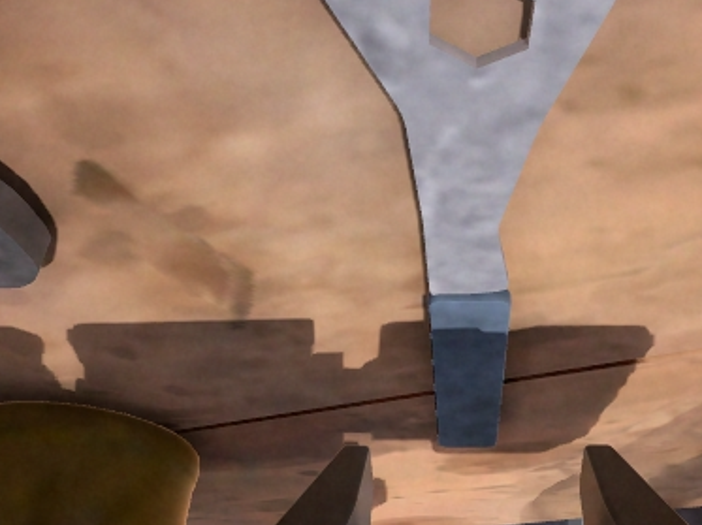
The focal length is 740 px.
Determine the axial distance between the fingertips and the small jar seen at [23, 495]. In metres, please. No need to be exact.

Approx. 0.05 metres

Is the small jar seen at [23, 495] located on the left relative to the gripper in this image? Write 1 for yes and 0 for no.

1

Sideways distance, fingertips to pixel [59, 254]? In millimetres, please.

Left 85 millimetres

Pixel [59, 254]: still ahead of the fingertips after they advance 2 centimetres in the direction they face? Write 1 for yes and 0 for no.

1

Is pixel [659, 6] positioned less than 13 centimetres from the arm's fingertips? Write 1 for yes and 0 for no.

1

